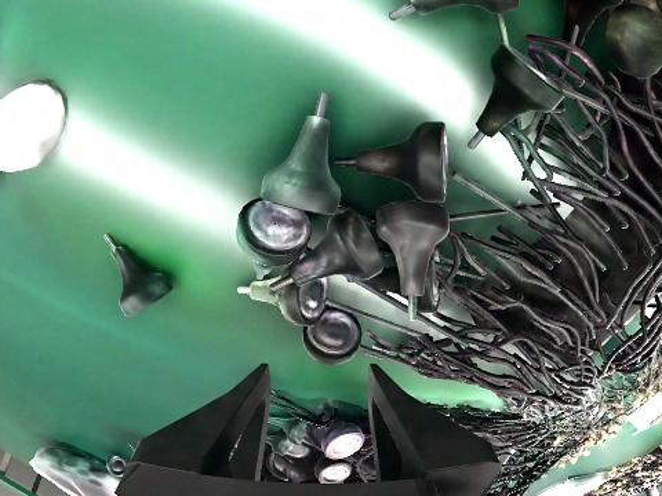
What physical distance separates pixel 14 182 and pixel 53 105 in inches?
2.22

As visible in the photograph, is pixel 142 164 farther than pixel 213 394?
No

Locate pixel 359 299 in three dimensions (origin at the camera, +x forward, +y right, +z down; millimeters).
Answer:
(160, 13, 24)

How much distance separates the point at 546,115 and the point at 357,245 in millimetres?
86

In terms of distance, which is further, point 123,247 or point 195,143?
point 123,247

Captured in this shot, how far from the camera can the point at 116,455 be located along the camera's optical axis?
11.73 inches

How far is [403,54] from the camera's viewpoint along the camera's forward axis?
0.334 feet

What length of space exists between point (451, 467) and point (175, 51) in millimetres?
144

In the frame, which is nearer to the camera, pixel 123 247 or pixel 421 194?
pixel 421 194

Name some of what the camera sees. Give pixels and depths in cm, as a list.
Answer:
- dark bell-shaped cone (341, 328): 15.2 cm

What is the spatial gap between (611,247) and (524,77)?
8.8 cm

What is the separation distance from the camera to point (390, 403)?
99mm

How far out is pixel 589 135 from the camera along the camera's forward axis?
10.1 cm

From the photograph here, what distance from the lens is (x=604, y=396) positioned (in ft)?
0.73

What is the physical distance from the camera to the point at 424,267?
0.12 metres

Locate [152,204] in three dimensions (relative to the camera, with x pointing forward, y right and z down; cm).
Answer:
(13.2, -7.4, -1.8)

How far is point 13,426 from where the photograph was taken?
32.2cm

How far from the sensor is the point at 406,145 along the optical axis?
0.10 meters
